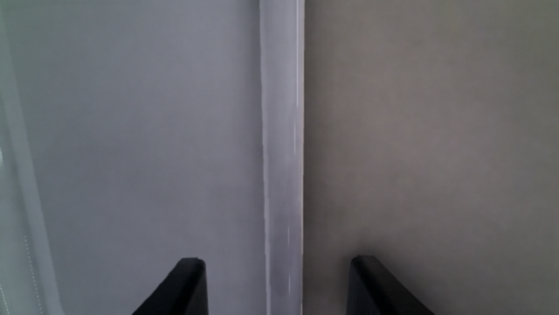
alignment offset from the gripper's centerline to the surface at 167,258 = Left: 3.7 centimeters, down: 2.1 centimeters.
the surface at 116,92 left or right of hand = Left.
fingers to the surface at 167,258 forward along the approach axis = 4.8 centimeters.
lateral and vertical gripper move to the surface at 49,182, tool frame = Left: 9.4 centimeters, down: 1.3 centimeters.
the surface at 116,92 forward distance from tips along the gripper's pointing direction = 5.9 centimeters.
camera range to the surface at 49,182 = 22.2 centimeters.
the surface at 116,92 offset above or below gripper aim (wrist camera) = Up: 3.5 centimeters.
